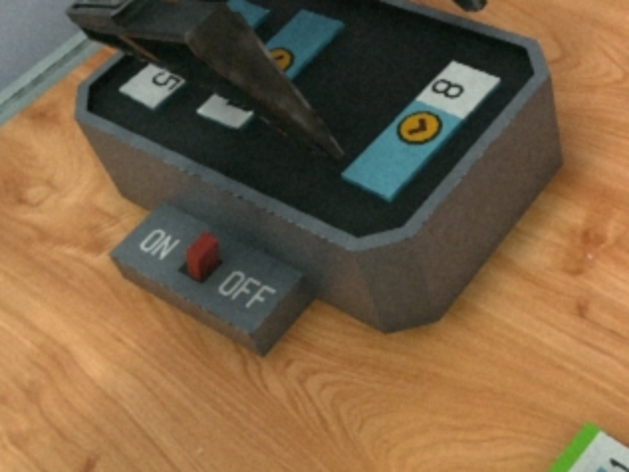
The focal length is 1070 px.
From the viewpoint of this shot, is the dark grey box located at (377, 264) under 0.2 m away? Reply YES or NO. NO.
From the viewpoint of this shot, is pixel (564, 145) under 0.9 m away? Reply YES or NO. YES.
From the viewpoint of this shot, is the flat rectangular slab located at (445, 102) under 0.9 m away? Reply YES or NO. YES.
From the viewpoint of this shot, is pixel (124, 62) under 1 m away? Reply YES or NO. YES.
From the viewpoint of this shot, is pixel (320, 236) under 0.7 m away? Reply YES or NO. YES.
